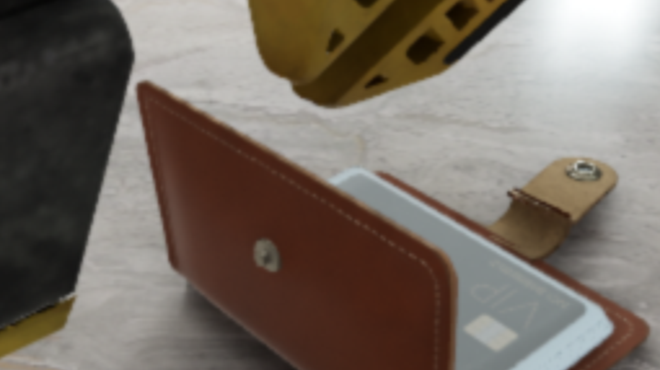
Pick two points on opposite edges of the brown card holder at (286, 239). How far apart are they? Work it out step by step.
Actual span ≈ 13.0 cm
Opposite edges: (168, 261), (641, 344)
Apparent span = √((641 - 168)² + (344 - 261)²) = 480 px
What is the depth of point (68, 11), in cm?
11.1
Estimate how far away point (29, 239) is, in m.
0.120
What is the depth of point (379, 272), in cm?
22.5
